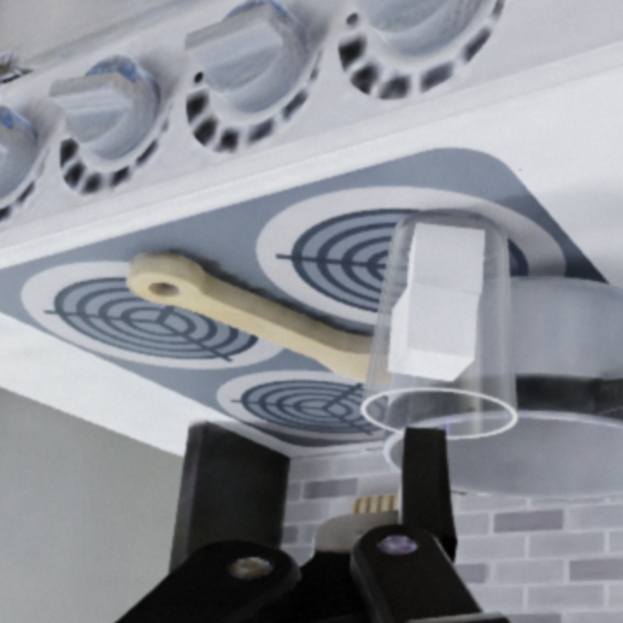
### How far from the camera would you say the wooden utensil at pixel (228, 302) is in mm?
~418 mm

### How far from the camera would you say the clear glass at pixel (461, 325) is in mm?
~325 mm

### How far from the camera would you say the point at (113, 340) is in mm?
~496 mm

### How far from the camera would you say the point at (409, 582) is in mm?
~112 mm

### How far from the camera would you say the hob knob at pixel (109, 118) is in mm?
~413 mm

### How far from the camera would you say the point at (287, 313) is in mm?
~436 mm

